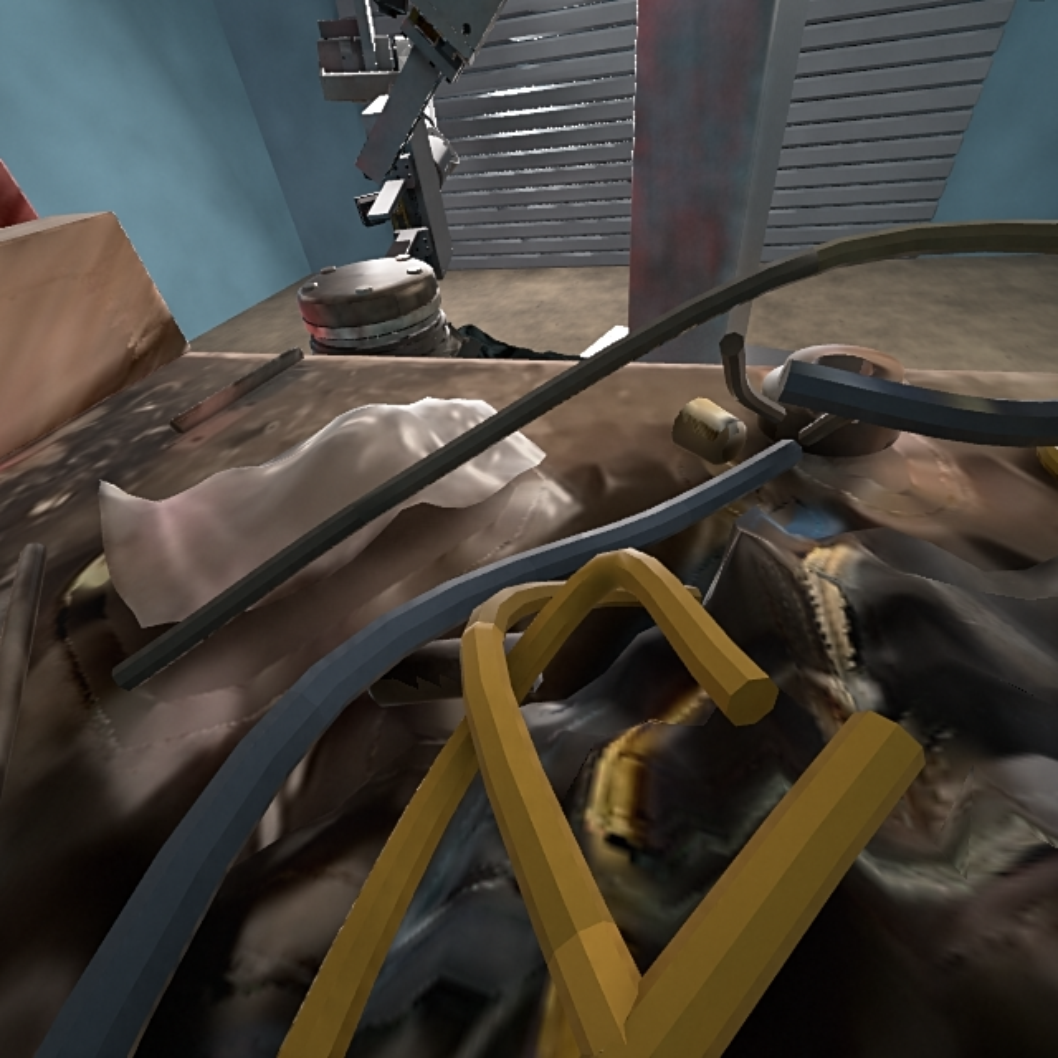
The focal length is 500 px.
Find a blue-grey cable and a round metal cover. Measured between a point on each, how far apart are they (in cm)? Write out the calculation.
Blue-grey cable: at (149, 916), depth ≈ 4.3 cm
Round metal cover: at (347, 295), depth ≈ 39.8 cm
Gap across the image ≈ 24.5 cm
Depth gap = 39.8 − 4.3 = 35.5 cm
Distance = √(gap across the image² + depth gap²) = √(24.5² + 35.5²) = 43.1 cm
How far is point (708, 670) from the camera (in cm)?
3.4
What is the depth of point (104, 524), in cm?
11.4
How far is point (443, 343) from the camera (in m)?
0.454
